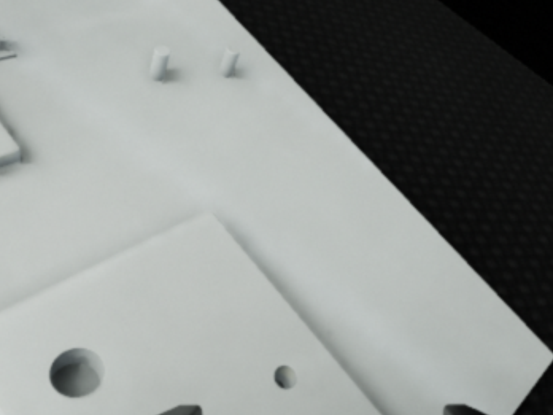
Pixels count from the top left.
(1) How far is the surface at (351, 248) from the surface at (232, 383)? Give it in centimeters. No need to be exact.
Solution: Going straight from the surface at (351, 248) to the surface at (232, 383) covers 10 cm.
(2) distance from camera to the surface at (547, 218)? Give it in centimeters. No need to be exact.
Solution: The distance between the lens and the surface at (547, 218) is 37 cm.
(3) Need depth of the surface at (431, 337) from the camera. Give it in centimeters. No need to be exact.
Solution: Along the camera's viewing axis, the surface at (431, 337) is 27 cm out.
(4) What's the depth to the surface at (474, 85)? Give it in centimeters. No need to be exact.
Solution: The surface at (474, 85) appears at a camera distance of 43 cm.
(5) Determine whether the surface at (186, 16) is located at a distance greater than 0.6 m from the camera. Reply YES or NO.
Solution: NO
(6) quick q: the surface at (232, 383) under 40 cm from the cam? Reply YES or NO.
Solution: YES
